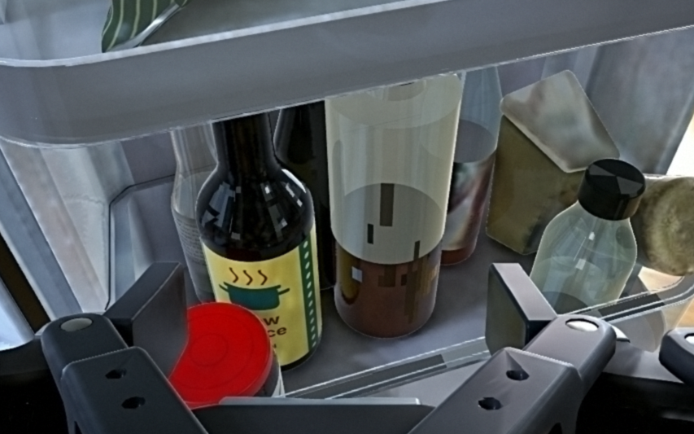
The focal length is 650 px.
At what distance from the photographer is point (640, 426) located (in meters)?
0.109

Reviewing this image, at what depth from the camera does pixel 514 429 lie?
7.6 centimetres

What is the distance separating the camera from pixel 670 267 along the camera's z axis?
35.9 cm

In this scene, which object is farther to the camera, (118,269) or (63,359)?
(118,269)

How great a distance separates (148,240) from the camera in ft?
1.524

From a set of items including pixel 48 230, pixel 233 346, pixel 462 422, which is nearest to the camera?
pixel 462 422

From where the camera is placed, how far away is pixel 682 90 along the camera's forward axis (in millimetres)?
386

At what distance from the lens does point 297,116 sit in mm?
376

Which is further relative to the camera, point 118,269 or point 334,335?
point 334,335

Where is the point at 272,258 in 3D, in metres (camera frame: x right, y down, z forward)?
(-0.040, 0.022, 0.348)

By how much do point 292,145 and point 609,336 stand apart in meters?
0.293

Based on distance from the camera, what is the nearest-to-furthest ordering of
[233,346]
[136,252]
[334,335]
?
1. [233,346]
2. [136,252]
3. [334,335]

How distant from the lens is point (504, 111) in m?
0.403

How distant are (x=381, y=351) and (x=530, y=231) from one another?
0.138 m

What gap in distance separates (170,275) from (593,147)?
0.321 m

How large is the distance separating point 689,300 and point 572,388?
0.322m

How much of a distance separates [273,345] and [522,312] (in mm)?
295

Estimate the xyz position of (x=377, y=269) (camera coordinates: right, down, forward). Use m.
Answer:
(0.018, 0.032, 0.395)

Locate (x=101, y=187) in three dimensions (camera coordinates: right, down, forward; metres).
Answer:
(-0.154, -0.018, 0.412)

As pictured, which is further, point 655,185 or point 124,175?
point 124,175

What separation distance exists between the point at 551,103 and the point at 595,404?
32.2 cm

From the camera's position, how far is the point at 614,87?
1.450 feet

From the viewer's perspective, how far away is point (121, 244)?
40.0 centimetres
